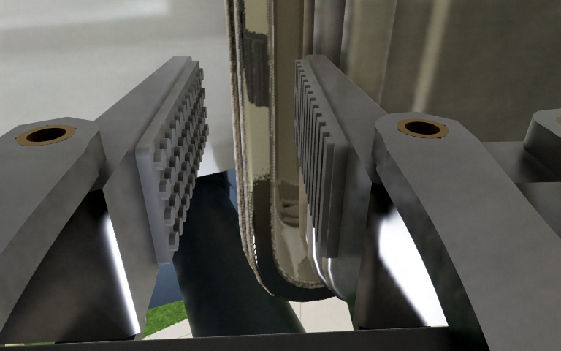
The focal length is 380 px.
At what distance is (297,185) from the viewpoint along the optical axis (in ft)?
0.59

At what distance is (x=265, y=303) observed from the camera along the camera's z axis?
53.5cm

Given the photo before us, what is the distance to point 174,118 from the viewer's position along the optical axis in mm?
70

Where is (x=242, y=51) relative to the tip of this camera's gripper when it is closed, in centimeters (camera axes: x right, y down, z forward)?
(-0.2, -1.5, 0.4)

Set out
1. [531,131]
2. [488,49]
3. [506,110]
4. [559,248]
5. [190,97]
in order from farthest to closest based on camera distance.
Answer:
[506,110] → [488,49] → [190,97] → [531,131] → [559,248]

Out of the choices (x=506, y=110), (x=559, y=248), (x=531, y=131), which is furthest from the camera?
(x=506, y=110)

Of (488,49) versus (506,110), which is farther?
(506,110)

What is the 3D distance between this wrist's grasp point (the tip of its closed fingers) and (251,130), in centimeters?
1.7

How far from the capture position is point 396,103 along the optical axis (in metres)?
0.14

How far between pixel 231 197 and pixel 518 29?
0.77m

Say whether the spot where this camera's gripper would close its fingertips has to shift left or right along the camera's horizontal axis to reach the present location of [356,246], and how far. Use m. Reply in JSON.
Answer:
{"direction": "right", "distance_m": 0.018}

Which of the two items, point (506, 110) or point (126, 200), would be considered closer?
point (126, 200)

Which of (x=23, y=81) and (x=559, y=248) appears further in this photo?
(x=23, y=81)

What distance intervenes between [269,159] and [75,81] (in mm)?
103

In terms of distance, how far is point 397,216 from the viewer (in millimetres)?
45

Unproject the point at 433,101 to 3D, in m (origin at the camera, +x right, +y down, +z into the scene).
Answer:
(0.056, -0.027, 0.141)

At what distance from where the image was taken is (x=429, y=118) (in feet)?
0.16

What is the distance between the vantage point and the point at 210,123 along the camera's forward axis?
6.67 inches

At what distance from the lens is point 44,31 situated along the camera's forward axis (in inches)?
6.68

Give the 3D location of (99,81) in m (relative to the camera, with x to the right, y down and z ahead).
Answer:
(-0.081, -0.042, 0.173)

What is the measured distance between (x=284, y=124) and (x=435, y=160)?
125 mm

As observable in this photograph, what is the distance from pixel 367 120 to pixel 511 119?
0.14 metres

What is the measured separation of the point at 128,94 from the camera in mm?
71

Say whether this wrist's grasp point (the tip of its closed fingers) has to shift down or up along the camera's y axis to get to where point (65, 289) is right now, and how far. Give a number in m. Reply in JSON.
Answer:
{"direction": "down", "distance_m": 0.034}

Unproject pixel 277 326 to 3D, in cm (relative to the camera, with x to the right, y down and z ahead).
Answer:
(-0.3, 19.7, 50.1)

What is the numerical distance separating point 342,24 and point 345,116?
0.182ft

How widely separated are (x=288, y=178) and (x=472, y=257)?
0.15 m
